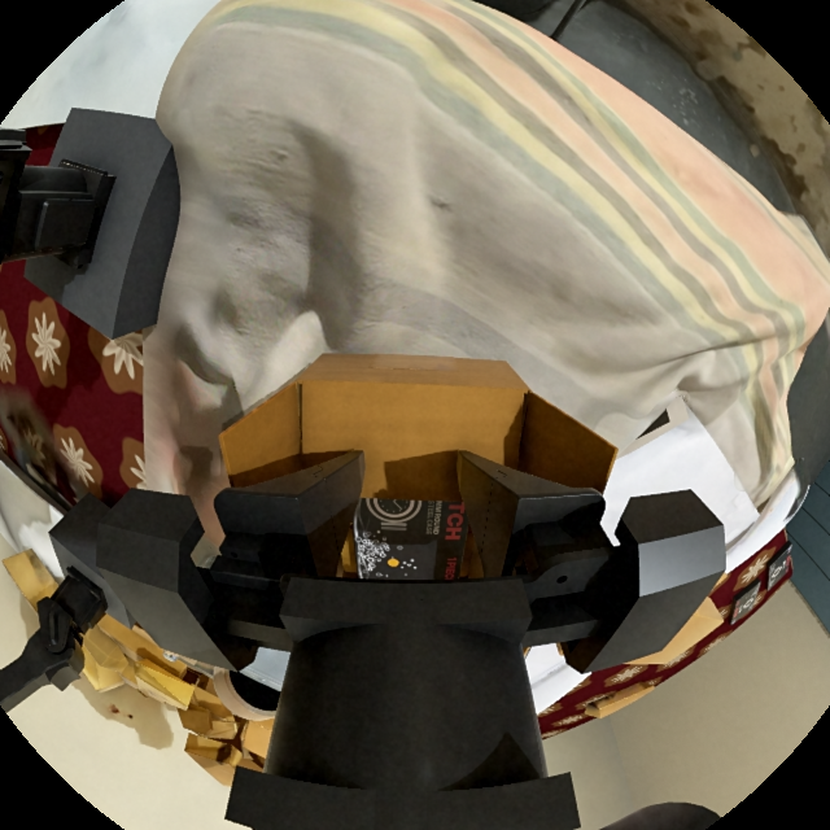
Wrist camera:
- How far should you strafe to line up with the spot at pixel (663,462)?
- 27 centimeters right
- What planar move lines the claw up with the spot at pixel (528,305), no forward motion?
- 8 centimeters right, then 6 centimeters up
- How far is the spot at pixel (528,305) in front of your fingers, counting only the direction they point?
- about 8 centimeters
- Robot, how far up or down in your own frame do you need to shift to line up with the spot at pixel (518,83)?
- 19 centimeters up
- Where is the spot at pixel (518,83) left-right relative to the gripper fingers, and how far?
- 5 centimeters right
- how far ahead of the gripper tips is the spot at pixel (518,83) along its axis
- about 3 centimeters
- What's the depth of the spot at pixel (663,462) in this frame?
- about 31 centimeters
